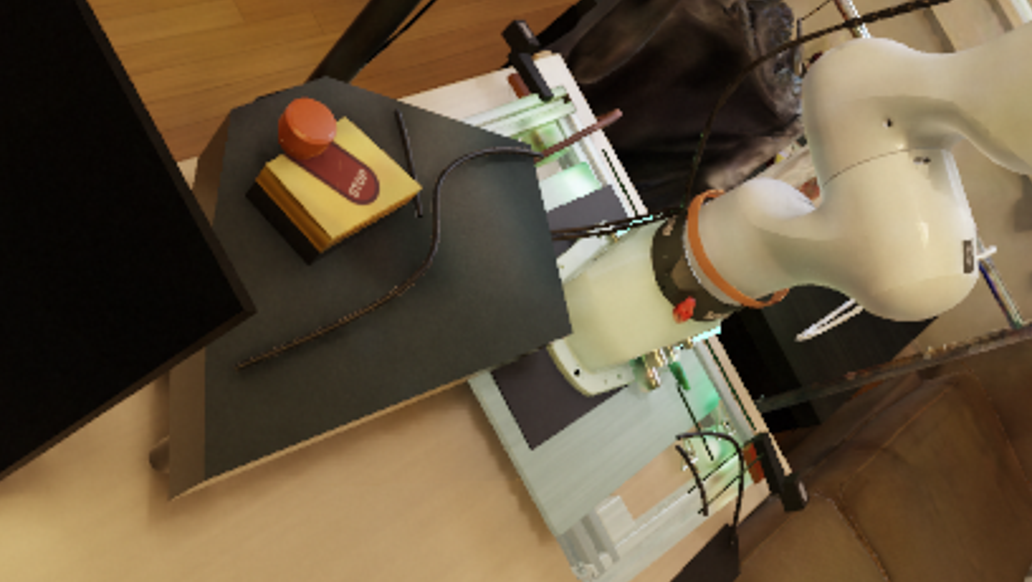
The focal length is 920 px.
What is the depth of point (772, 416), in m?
1.762
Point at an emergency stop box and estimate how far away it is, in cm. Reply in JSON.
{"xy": [319, 150], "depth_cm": 67.8}
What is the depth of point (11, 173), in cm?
51.7
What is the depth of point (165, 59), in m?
1.690
